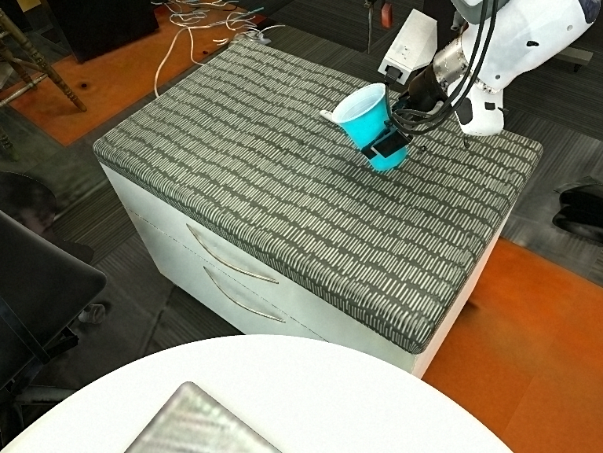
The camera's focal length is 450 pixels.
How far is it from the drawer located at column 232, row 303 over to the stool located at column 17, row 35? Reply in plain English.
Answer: The vector from the drawer located at column 232, row 303 to the stool located at column 17, row 35 has a length of 1398 mm.
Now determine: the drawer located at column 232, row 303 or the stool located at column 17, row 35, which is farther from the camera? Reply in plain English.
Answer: As for the drawer located at column 232, row 303 and the stool located at column 17, row 35, the farther away is the stool.
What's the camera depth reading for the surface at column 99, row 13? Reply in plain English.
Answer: The distance from the camera to the surface at column 99, row 13 comes out to 2125 mm.
